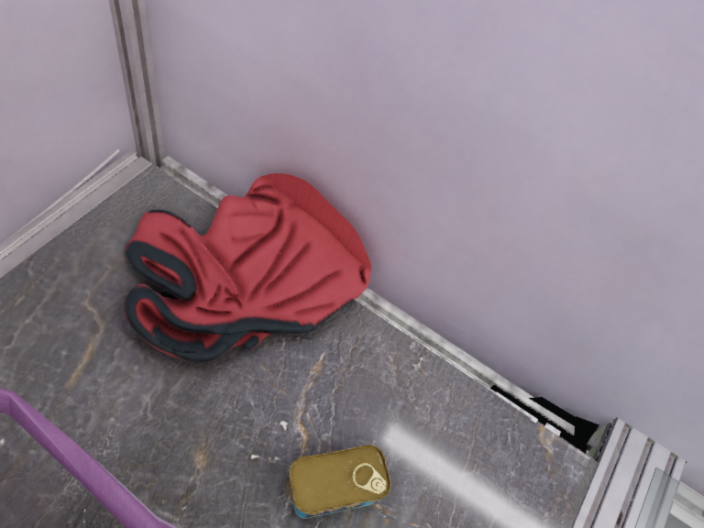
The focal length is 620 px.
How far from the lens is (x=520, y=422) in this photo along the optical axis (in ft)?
2.408

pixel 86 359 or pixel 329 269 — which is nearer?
pixel 86 359

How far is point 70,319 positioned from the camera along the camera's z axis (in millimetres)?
716

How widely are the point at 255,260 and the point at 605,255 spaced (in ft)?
1.296

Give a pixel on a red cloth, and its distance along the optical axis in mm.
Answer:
(247, 270), 747 mm

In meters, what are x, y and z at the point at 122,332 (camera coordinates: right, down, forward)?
(-0.267, 0.079, 0.717)

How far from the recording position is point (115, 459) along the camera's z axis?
639 mm

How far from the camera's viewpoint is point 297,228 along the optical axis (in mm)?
789

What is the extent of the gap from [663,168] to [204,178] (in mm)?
635

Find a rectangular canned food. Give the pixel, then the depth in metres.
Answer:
(323,485), 0.611 metres

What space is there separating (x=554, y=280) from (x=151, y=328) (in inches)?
17.47

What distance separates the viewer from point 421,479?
677 mm

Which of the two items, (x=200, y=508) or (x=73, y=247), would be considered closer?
(x=200, y=508)

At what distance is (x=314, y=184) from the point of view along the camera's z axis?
2.566ft

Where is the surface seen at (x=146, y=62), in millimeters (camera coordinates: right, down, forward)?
(-262, -256, 785)

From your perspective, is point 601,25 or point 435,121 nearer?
point 601,25

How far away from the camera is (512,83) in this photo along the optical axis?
53.0 cm

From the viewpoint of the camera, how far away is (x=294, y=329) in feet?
2.405

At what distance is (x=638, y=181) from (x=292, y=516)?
0.463m
